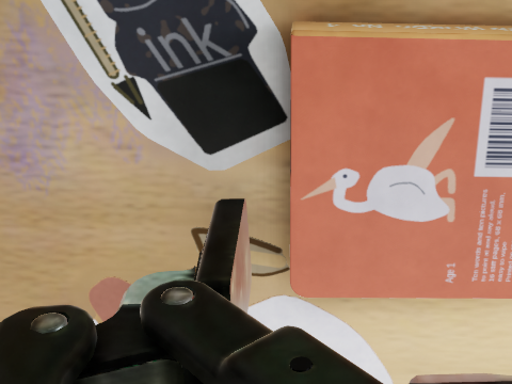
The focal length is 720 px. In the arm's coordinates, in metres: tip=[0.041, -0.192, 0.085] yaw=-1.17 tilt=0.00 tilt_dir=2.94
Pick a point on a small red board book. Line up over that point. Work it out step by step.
Small red board book: pixel (421, 217)
Spot straight below the gripper: (423, 183)
Offset right in the picture ≈ 0.000 m
Offset up in the picture ≈ -0.010 m
Picture right, in the arm's axes = (cos(yaw), sin(yaw)) = (cos(-1.17), sin(-1.17)) = (0.390, -0.921)
Picture up, in the arm's axes = (-sin(yaw), cos(yaw)) = (0.921, 0.390)
Move = offset right × picture right + offset up × picture up = 0.000 × (0.390, -0.921) + (-0.010) × (0.921, 0.390) = (-0.009, -0.004) m
Goal = tip + move = (0.041, -0.192) + (-0.009, -0.004) = (0.032, -0.196) m
Distance to move = √((-0.009)² + (-0.004)²) = 0.010 m
Lined up already (within 0.02 m)? 0.010 < 0.02, so yes
